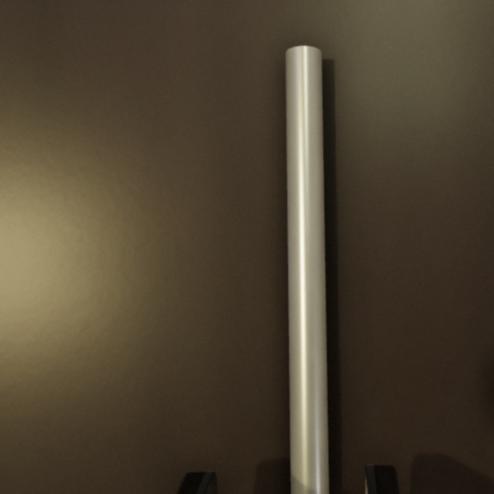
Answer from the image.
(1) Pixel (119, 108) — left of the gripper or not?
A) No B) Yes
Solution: B
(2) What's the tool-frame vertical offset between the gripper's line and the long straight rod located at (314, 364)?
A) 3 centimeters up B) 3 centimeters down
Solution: A
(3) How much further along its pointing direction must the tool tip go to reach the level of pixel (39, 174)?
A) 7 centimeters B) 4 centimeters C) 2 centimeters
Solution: B
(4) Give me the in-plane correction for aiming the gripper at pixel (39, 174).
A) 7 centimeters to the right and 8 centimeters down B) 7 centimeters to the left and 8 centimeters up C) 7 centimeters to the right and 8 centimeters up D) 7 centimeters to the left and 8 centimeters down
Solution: B
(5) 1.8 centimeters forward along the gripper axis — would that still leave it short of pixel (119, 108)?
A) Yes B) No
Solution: A
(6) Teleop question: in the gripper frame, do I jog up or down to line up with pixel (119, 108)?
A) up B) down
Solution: A
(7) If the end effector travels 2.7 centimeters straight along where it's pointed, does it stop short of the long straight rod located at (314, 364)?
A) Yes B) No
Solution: B
